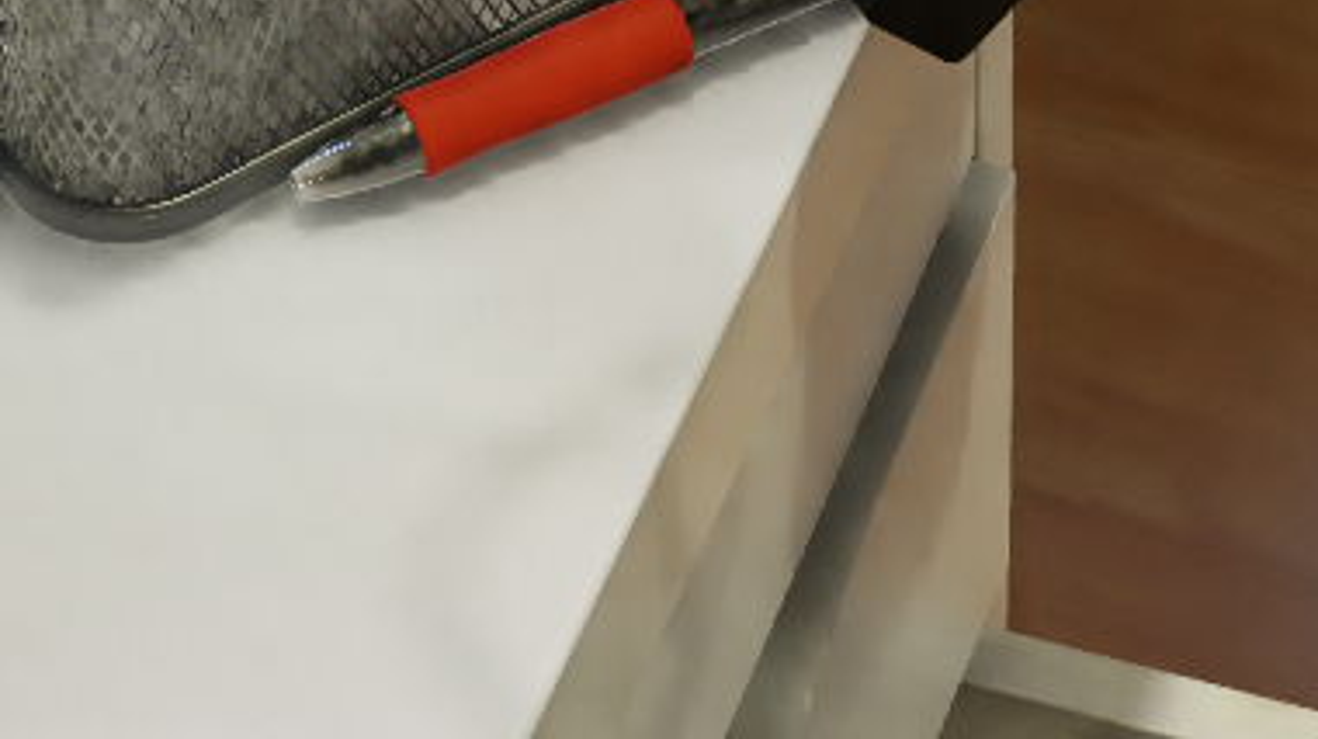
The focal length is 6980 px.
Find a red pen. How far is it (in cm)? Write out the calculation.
Pixel: (737, 8)
Edge pixels: (607, 3), (644, 90)
Apparent size = √((644 - 607)² + (90 - 3)²) = 95 px
Actual size ≈ 1.2 cm
Depth = focal length × actual size / apparent size = 6980 × 1.2 / 95 = 88.2 cm
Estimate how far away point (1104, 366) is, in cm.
181.2
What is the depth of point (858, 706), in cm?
107.7
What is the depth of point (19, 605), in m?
0.849
